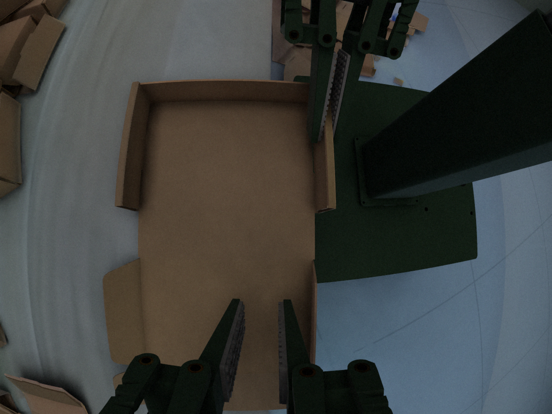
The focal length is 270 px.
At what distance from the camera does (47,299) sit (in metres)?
0.182

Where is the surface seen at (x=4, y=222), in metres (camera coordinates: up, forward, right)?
(-0.016, 0.181, -0.283)

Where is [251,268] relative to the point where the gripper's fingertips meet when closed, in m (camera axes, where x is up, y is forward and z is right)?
(0.021, 0.048, -0.010)

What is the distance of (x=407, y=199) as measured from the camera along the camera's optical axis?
65.8cm

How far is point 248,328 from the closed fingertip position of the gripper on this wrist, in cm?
5.2

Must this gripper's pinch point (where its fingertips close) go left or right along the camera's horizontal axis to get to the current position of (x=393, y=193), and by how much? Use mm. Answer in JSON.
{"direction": "right", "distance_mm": 271}

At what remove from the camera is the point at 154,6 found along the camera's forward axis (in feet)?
0.730

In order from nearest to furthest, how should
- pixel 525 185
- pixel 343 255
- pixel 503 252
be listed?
1. pixel 343 255
2. pixel 503 252
3. pixel 525 185

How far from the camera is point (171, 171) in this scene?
0.206 m

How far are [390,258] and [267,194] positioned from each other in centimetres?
54.8

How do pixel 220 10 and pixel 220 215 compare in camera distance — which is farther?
pixel 220 10

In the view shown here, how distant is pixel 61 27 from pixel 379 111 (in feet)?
2.413

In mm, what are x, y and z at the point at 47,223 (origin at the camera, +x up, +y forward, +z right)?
(-15, 189, -213)

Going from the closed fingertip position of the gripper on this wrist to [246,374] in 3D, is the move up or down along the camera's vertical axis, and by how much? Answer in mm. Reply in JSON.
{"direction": "down", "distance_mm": 71}

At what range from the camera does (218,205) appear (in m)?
0.207

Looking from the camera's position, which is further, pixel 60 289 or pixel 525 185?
pixel 525 185

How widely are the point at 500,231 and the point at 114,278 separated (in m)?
1.588

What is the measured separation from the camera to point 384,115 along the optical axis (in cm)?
68.9

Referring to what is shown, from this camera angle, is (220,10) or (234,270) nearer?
(234,270)

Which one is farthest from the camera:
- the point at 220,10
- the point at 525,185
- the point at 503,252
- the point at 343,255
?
the point at 525,185

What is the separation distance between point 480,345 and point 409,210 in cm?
106.9

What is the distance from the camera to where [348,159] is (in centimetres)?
66.2

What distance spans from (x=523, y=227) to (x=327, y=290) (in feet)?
4.184

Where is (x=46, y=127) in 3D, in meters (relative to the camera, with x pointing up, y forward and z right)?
(0.081, 0.197, -0.232)

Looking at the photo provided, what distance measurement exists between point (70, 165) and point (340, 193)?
570 mm

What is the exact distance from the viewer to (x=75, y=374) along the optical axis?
0.176 metres

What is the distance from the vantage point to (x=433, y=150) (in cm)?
37.8
